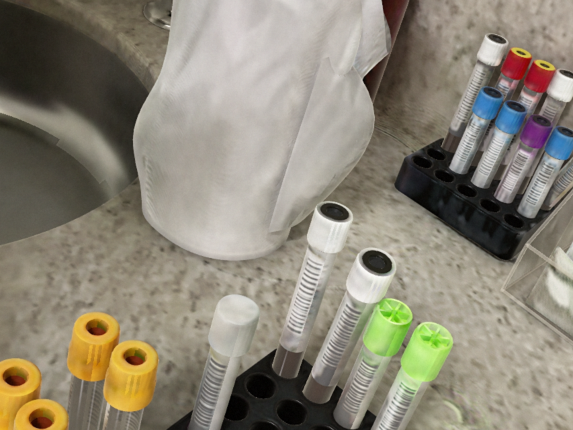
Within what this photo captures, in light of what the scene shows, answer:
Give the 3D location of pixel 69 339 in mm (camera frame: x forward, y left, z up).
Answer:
(387, 101, -58)

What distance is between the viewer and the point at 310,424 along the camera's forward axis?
0.35 metres

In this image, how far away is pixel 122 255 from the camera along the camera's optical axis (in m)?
0.44

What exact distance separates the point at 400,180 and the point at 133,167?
222mm

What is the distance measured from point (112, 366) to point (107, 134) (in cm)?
44.2

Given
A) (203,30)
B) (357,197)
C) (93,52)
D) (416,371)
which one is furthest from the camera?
(93,52)

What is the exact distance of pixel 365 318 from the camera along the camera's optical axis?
32.6 centimetres

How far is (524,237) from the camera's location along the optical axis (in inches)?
20.38

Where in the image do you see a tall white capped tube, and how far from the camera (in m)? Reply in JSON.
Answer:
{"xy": [324, 235], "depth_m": 0.328}

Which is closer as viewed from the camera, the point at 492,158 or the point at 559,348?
the point at 559,348

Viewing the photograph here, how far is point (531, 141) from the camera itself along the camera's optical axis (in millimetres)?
503

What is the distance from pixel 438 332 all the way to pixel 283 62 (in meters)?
0.15

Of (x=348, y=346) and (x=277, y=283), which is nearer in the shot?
(x=348, y=346)

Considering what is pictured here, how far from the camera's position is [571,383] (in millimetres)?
447

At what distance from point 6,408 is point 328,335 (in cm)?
13.7

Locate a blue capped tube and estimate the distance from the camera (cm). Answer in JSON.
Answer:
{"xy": [476, 124], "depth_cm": 52.6}

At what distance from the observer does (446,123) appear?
1.976 feet

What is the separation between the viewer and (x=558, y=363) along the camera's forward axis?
0.46 metres

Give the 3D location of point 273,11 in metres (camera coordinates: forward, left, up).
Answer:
(0.370, 0.006, 0.091)

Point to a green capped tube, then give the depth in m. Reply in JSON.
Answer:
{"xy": [408, 391], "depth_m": 0.325}
